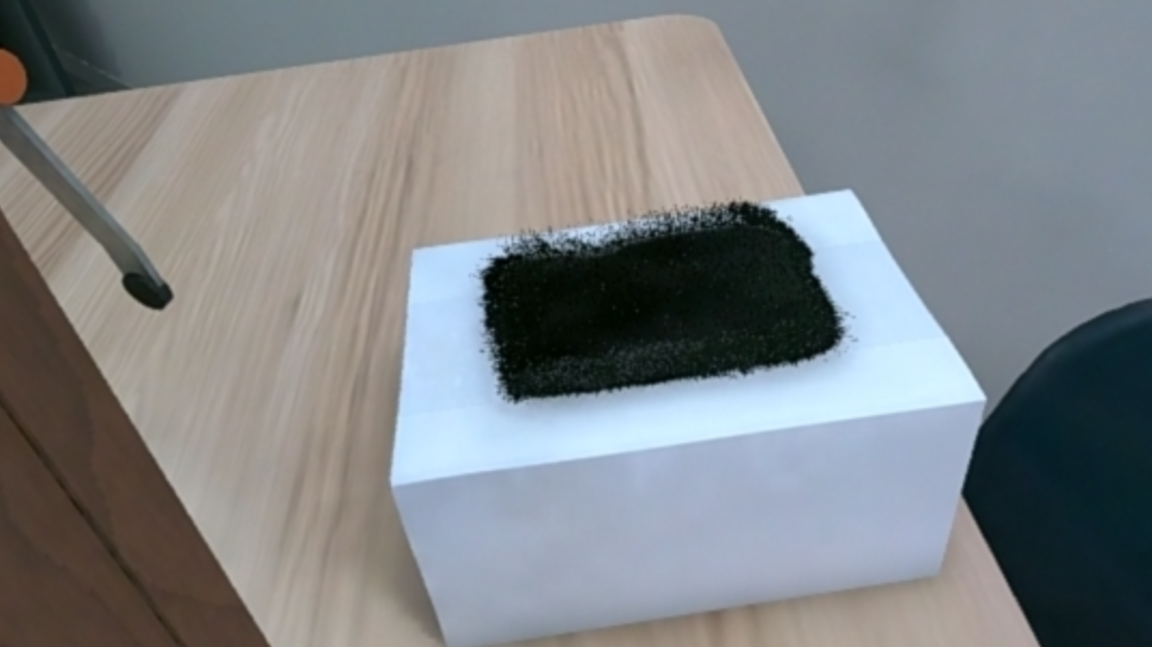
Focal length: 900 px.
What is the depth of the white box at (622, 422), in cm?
23.7
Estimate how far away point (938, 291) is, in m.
0.939
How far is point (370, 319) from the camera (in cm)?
41.9
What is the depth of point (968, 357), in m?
0.958
